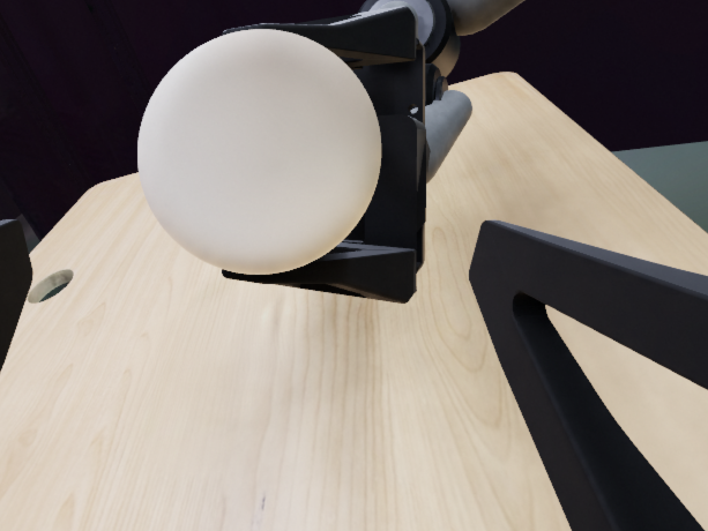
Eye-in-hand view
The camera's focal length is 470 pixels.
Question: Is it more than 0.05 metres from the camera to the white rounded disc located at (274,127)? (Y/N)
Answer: Y

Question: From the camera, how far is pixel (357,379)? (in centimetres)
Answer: 28.5

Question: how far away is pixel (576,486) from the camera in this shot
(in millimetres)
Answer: 85

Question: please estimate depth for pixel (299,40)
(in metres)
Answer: 0.108

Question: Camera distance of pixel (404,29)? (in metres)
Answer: 0.163

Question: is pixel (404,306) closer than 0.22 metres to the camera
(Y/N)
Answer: N

